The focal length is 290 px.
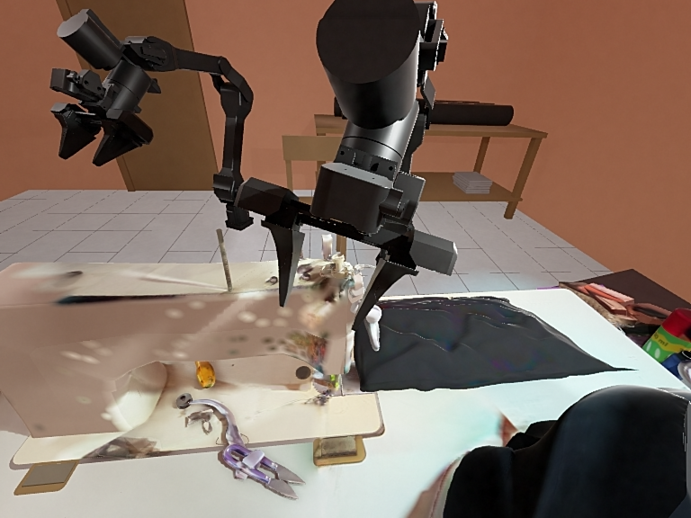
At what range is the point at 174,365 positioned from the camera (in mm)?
485

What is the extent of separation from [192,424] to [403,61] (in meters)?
0.487

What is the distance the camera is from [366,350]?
1.663ft

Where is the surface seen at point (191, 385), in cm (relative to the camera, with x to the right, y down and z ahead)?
(-24.3, 19.9, 45.6)

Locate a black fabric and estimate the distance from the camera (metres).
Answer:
(467, 352), 0.497 metres

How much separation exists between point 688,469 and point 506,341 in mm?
302

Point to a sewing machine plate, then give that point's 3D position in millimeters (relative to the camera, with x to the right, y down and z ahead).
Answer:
[347, 387], at (4, 205, 463)

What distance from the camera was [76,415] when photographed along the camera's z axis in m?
0.375

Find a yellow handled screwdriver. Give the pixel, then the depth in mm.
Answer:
[209, 374], 449 mm

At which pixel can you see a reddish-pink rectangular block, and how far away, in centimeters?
[617,303], 73.9 centimeters

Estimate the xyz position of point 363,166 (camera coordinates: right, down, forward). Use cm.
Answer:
(1.4, -7.3, 23.0)

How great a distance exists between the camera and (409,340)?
514 mm

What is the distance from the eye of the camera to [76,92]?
465 millimetres

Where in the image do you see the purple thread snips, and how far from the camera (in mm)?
(233,440), 385 mm

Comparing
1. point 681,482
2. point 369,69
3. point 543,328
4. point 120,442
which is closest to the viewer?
point 369,69

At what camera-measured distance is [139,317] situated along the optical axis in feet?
1.041

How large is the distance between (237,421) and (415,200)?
404mm

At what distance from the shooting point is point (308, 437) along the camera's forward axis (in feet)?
1.303

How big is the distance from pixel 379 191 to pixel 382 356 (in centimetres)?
38.0

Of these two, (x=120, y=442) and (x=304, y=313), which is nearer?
(x=304, y=313)

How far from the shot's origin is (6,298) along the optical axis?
0.296 metres

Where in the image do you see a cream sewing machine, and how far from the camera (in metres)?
(107, 337), 0.325 metres

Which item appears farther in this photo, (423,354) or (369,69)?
(423,354)
